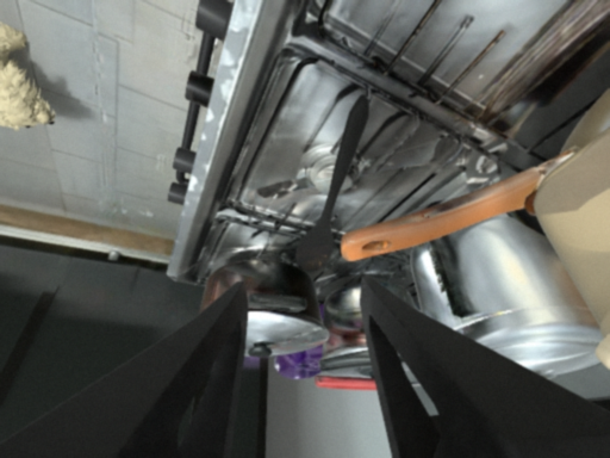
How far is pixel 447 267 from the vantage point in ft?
1.212

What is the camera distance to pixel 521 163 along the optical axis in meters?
0.382

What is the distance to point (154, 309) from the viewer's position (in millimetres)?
1740

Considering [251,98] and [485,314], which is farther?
[485,314]

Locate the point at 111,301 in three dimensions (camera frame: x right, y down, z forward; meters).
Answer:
(-1.096, 0.408, 1.664)

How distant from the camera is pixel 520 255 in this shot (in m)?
0.342

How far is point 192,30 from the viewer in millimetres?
1017

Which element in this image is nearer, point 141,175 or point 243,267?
point 243,267

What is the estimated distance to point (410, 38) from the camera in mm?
223

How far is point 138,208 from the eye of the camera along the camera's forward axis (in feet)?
5.769

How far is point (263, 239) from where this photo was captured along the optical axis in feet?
1.645

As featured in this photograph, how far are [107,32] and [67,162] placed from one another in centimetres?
75.8

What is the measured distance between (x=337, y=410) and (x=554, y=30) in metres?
1.212

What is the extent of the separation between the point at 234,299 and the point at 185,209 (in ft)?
1.218

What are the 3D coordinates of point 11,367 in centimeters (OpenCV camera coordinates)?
(-132.4, 62.6, 132.5)

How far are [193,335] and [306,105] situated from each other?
0.282m

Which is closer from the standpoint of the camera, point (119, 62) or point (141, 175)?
point (119, 62)

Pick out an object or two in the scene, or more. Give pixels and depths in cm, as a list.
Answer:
- dark cooking utensil (312, 255): 45.5 cm
